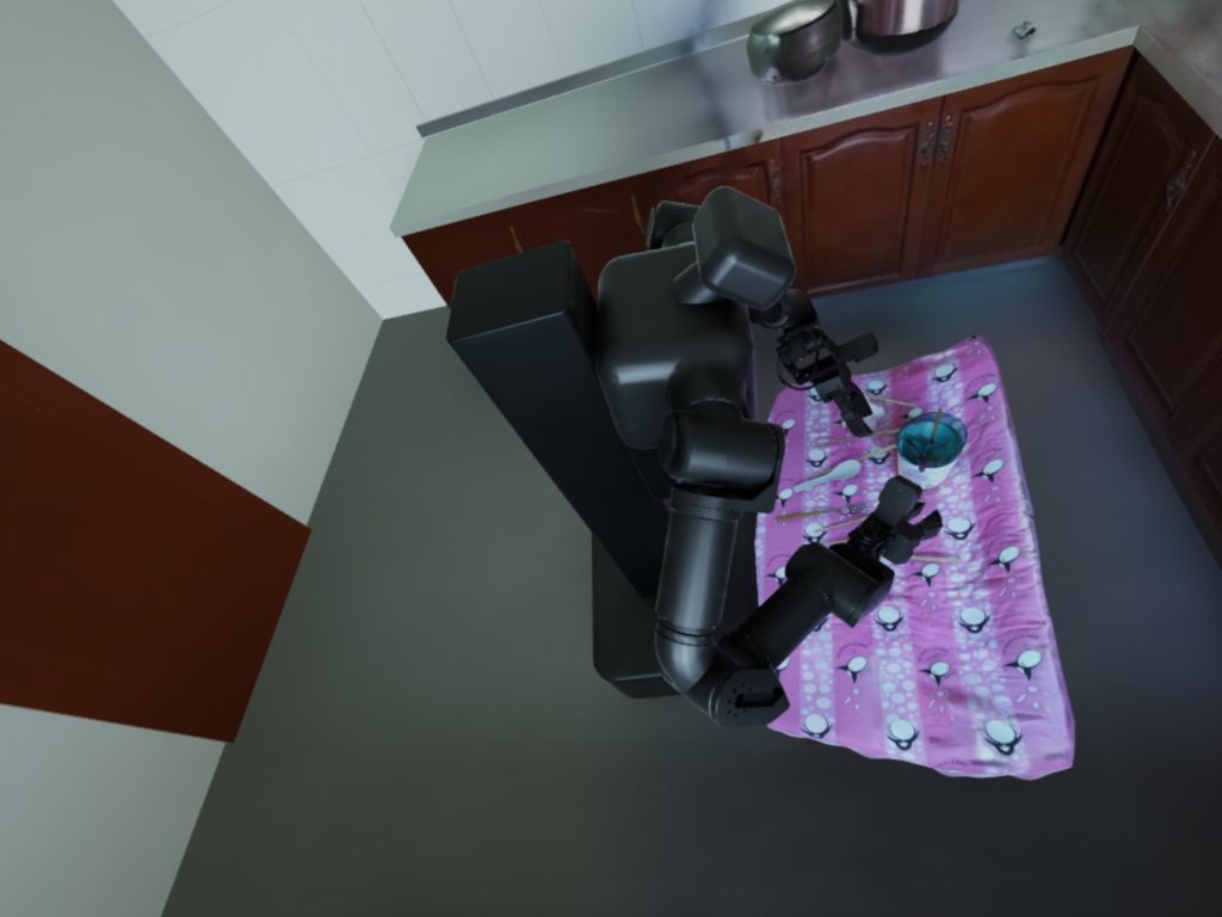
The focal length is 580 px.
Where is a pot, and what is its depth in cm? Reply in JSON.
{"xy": [815, 35], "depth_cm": 164.7}
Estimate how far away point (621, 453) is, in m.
1.00
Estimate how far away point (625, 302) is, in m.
0.82
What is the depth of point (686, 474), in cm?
69.1
